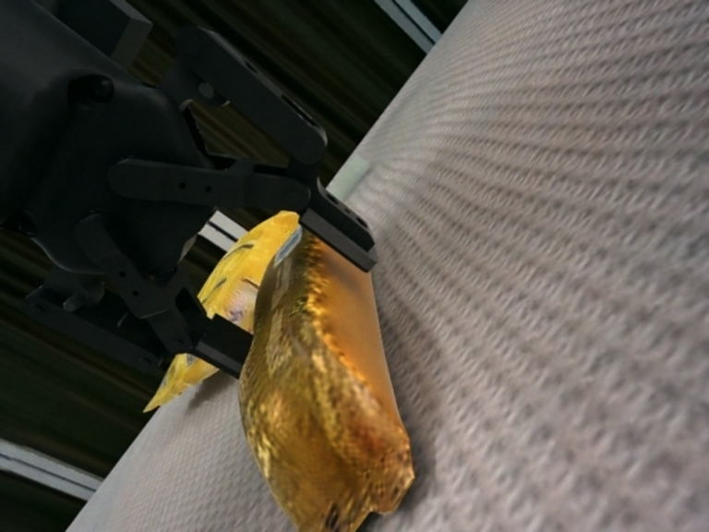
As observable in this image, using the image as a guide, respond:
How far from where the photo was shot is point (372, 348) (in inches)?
5.89

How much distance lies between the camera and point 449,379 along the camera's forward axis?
0.131 m

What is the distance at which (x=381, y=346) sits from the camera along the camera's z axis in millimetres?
162

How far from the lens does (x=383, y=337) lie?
7.12 inches

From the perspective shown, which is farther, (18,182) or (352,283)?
(352,283)

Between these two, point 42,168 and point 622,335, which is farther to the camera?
point 42,168

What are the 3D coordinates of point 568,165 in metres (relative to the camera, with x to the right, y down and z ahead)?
(0.079, -0.037, 0.148)

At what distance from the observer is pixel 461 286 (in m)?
0.157

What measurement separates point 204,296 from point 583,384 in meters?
0.382

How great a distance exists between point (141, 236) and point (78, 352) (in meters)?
0.700

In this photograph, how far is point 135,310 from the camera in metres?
0.163

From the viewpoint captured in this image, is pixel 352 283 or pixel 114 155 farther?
pixel 352 283

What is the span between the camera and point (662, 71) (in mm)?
137

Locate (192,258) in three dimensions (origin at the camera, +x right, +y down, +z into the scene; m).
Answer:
(-0.312, -0.015, 0.772)

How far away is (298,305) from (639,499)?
0.106 m

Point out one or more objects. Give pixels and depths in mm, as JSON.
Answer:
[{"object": "gold snack package", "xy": [335, 356], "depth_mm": 127}]

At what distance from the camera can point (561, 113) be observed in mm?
173

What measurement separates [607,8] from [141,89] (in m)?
0.214
